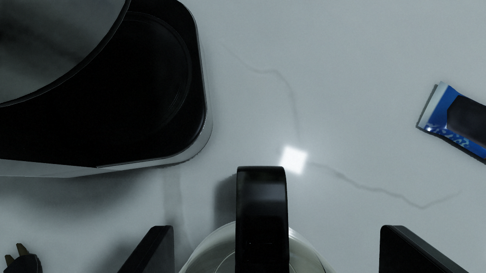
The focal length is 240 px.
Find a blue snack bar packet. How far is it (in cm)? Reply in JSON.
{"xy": [451, 113], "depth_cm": 22.1}
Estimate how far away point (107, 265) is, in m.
0.212
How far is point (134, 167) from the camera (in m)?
0.210
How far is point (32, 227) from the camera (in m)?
0.219
